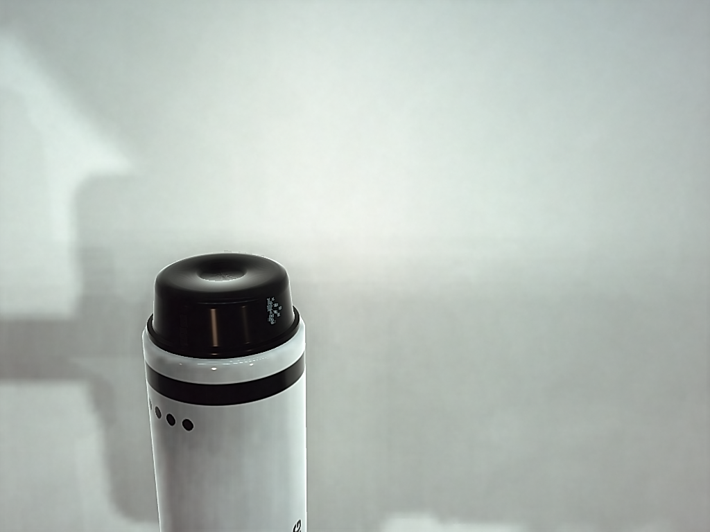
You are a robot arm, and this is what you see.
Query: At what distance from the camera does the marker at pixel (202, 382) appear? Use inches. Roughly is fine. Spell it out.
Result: Three inches
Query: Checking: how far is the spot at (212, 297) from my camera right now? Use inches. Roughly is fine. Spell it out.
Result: Three inches
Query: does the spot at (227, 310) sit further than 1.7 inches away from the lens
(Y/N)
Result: Y
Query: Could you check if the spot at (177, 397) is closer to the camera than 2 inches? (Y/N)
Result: N
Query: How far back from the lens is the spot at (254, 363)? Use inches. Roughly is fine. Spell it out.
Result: Three inches
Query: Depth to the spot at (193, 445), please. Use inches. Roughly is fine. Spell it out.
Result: Three inches
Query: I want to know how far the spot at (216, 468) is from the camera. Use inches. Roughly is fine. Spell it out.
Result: Three inches
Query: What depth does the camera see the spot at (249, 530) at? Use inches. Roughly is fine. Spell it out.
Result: Three inches
